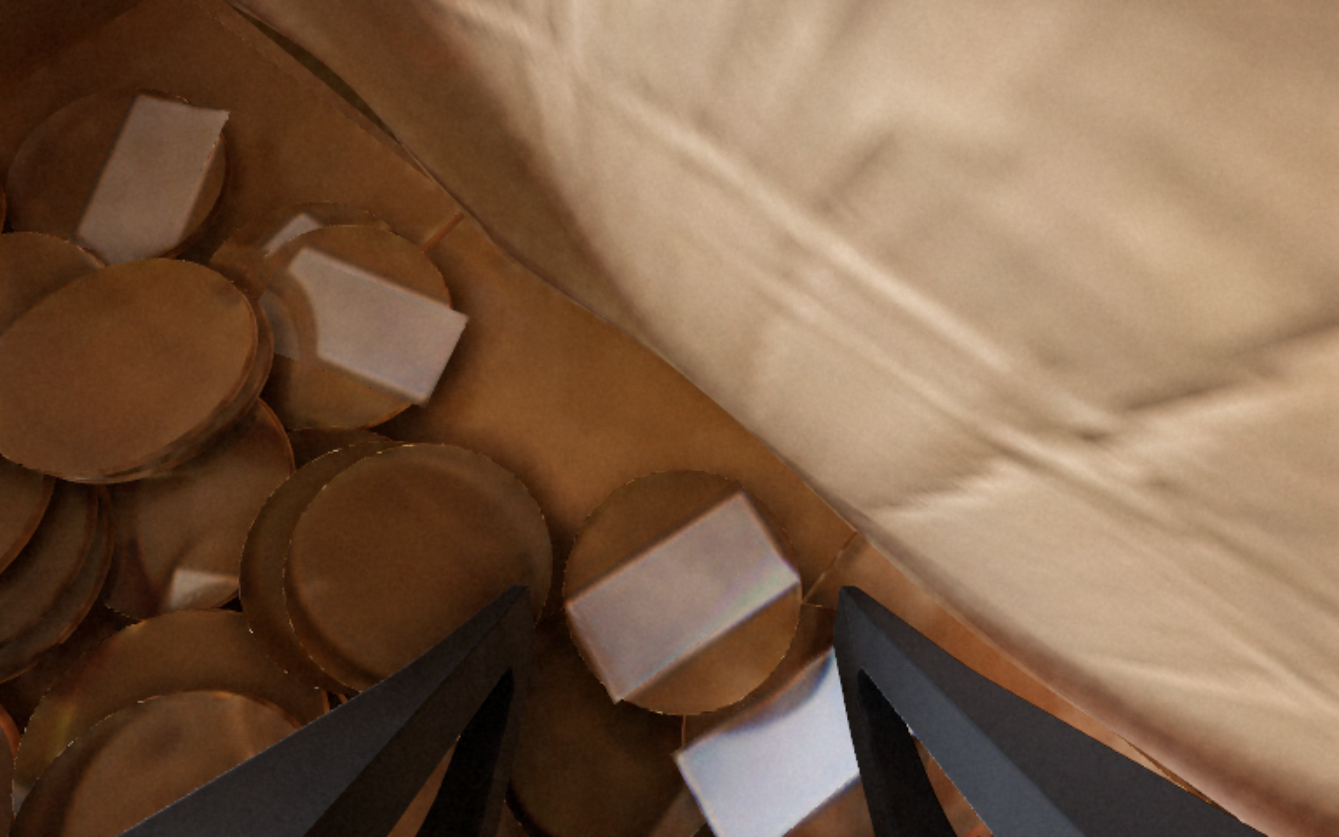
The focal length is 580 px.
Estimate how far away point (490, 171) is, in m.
0.099
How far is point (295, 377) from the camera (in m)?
0.127
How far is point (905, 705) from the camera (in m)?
0.080
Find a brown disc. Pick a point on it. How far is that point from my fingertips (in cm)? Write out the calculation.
Where the fingertips would meet: at (683, 610), depth ≈ 11.2 cm
Brown disc: at (693, 571), depth ≈ 12.3 cm
Forward = object depth - fingertip depth = 12.3 - 11.2 = 1.1 cm
Right of the fingertips ≈ 0.2 cm
Down from the fingertips ≈ -0.5 cm
Total distance = √(forward² + right² + down²) = √(1.1² + 0.2² + (-0.5)²) = 1.2 cm
